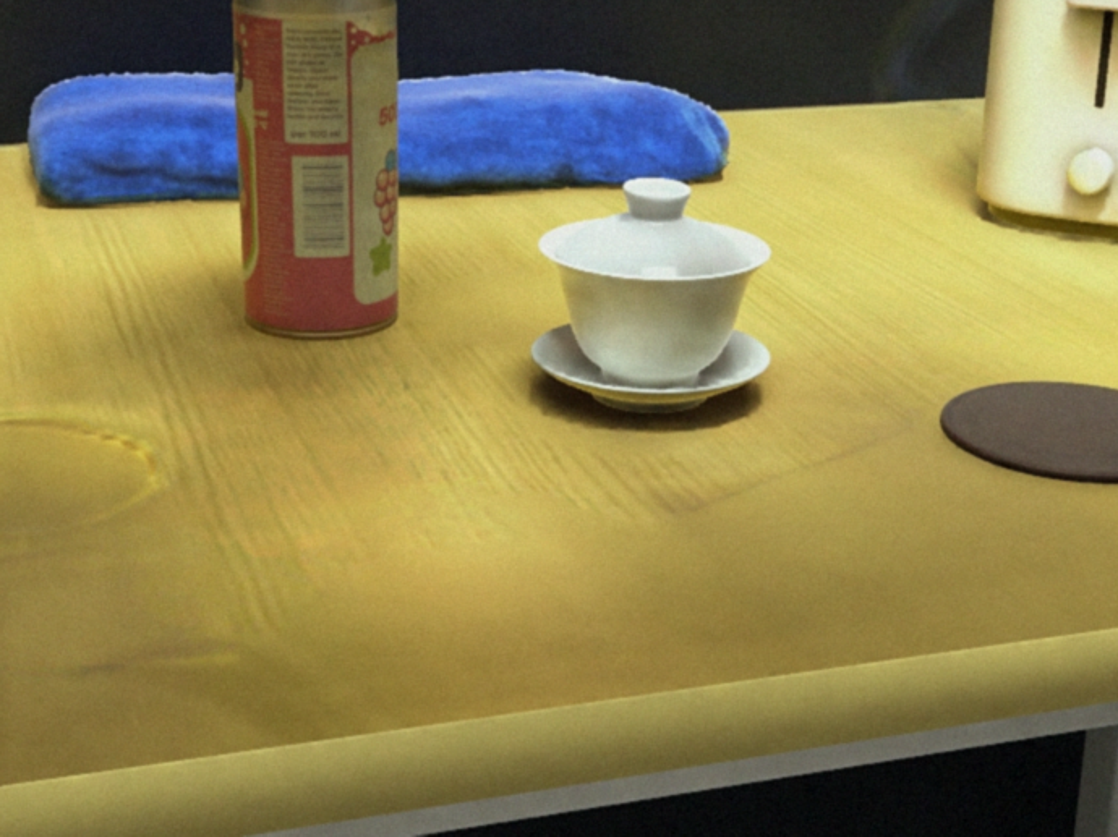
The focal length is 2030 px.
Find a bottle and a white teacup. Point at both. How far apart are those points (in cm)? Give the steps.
Bottle: pixel (310, 8), depth ≈ 79.1 cm
White teacup: pixel (634, 313), depth ≈ 73.9 cm
Offset across the image ≈ 17.4 cm
Depth offset = 79.1 − 73.9 = 5.2 cm
Distance = √(offset across the image² + depth offset²) = √(17.4² + 5.2²) = 18.2 cm
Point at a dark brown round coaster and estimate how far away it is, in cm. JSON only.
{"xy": [1079, 433], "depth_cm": 74.7}
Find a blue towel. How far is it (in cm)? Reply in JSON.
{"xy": [478, 146], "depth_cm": 107.2}
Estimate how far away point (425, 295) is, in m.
0.901
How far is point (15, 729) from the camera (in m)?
0.528
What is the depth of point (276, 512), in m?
0.667
